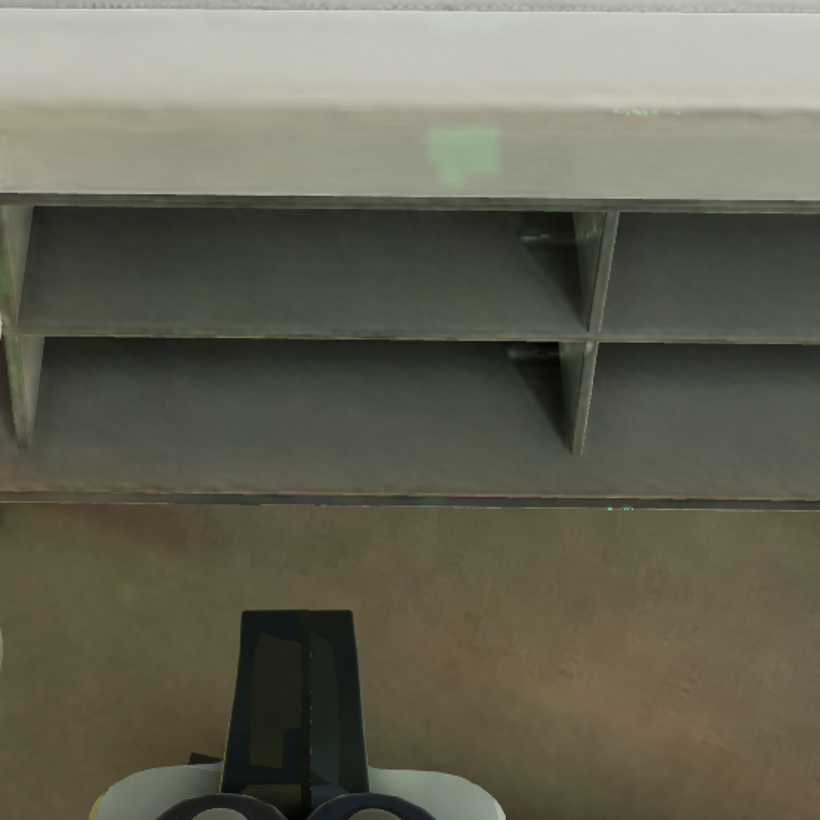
[INFO] sideways offset of point <810, 263> from fingertips (meters; count right as positive): 0.071
[INFO] point <497, 303> left/right of gripper: right
[INFO] jaw tip to point <375, 316> distance (meters): 0.053
[INFO] point <810, 263> depth (meters): 0.186
[INFO] fingertip approach distance point <497, 303> (meters): 0.043
